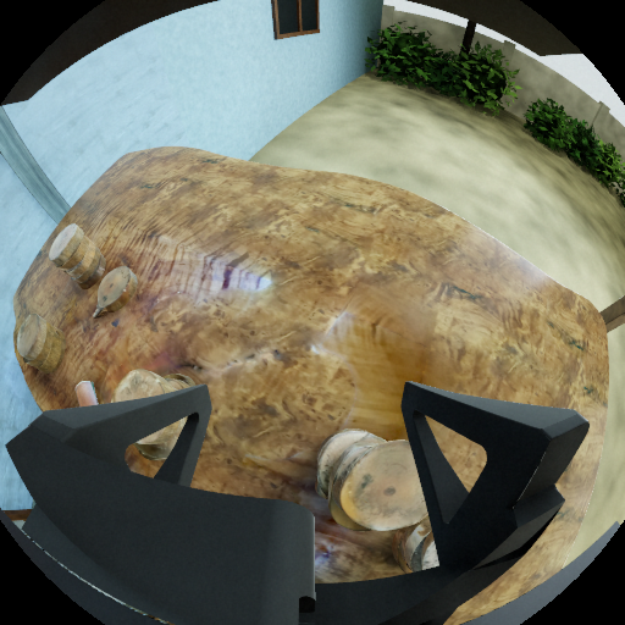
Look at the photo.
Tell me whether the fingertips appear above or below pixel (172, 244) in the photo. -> below
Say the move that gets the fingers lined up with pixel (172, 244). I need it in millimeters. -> left 223 mm and up 74 mm
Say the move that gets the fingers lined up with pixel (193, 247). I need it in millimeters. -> left 180 mm and up 67 mm
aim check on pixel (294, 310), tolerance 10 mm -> no
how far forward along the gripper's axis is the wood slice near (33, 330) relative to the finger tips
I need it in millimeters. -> ~107 mm
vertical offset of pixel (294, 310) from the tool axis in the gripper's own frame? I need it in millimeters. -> down 15 mm
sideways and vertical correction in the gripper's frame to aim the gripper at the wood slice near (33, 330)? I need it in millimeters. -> left 404 mm and down 17 mm
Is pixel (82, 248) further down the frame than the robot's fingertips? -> no
